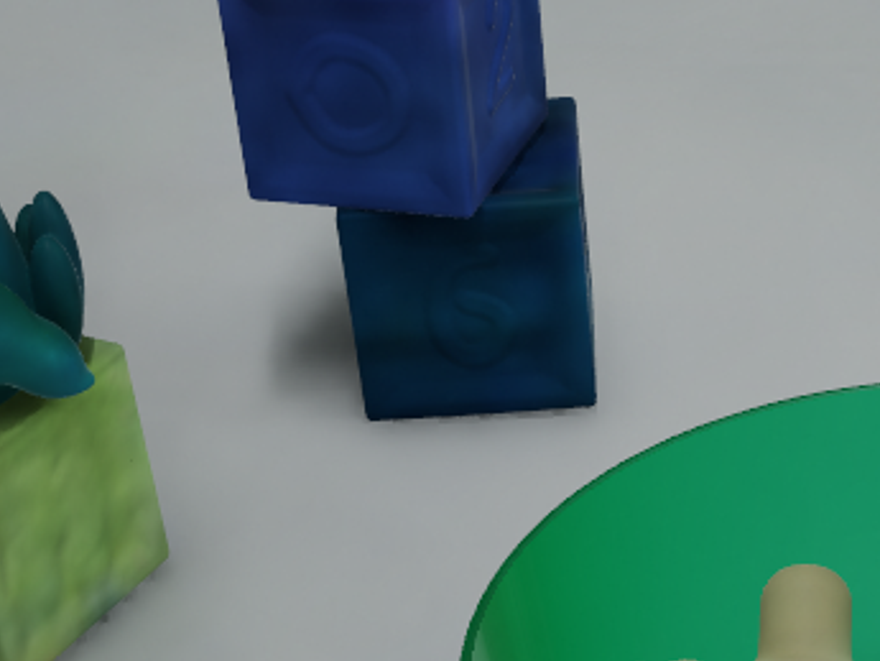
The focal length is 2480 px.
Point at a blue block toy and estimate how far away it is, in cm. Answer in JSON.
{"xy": [350, 29], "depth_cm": 52.3}
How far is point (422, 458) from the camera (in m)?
0.568
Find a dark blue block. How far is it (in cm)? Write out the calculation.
Location: (434, 325)
Opposite edges: (344, 272), (589, 250)
Apparent size = √((589 - 344)² + (272 - 250)²) = 246 px
Actual size ≈ 5.5 cm
Depth = focal length · actual size / apparent size = 2480 · 5.5 / 246 = 55.4 cm
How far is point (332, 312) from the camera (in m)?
0.624
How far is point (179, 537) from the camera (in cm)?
54.7
